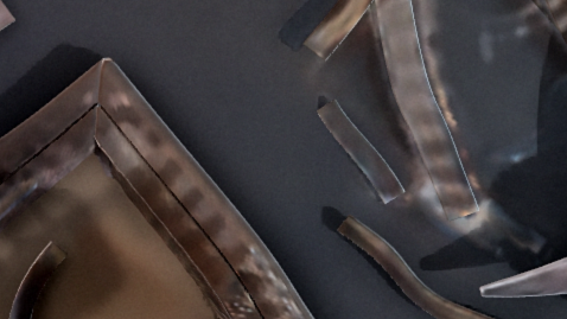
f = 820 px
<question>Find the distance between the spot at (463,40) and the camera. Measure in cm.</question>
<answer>15.6 cm</answer>
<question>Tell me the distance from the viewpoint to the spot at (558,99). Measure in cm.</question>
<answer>15.5 cm</answer>
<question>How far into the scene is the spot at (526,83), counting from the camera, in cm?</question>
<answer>15.5 cm</answer>
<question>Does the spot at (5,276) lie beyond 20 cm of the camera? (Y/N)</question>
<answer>N</answer>
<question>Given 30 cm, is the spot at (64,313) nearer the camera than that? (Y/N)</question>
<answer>Y</answer>
